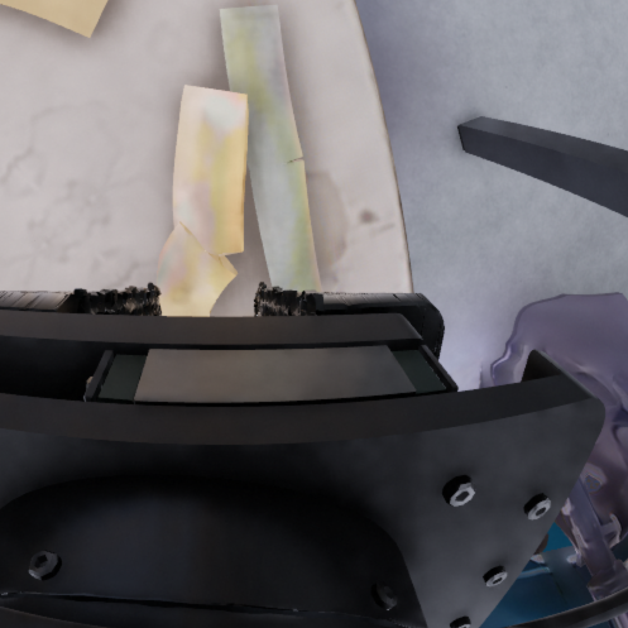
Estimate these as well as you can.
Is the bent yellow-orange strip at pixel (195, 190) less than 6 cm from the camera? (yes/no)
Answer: No.
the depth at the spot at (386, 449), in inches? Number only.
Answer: 1.7
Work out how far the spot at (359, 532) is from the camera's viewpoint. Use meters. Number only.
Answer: 0.042
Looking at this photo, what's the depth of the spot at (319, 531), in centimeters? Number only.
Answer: 3.9
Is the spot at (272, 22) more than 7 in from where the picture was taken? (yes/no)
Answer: No.
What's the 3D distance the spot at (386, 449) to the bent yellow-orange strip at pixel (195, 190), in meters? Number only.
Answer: 0.115
